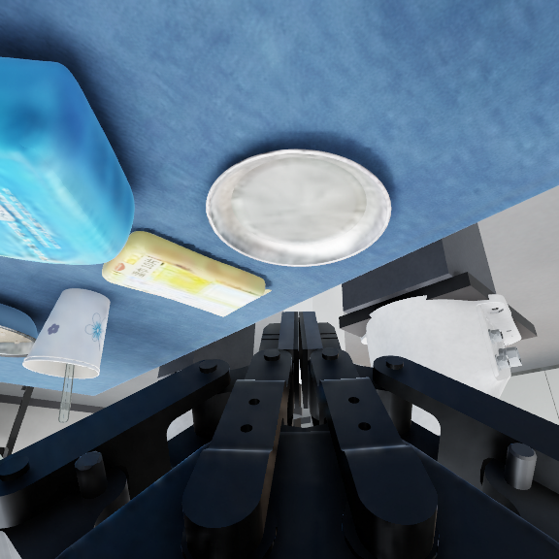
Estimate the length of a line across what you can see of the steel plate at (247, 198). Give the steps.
Actual span: about 13.7 cm
Edges: (205, 208), (391, 208)
Span in the image = 391 - 205 = 186 px
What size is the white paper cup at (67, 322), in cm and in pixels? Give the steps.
Actual span: about 10.3 cm
Edges: (59, 376), (73, 288)
Span in the image = sqrt((73 - 59)^2 + (376 - 288)^2) = 89 px
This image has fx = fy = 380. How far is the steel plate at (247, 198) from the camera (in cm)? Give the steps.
Depth = focal length * actual span / span in the image = 380 * 13.7 / 186 = 28.0 cm
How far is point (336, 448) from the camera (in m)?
0.075
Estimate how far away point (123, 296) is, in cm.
44.6
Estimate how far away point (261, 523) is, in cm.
5.8
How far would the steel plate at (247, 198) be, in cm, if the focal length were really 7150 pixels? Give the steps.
Depth = focal length * actual span / span in the image = 7150 * 13.7 / 186 = 526.6 cm
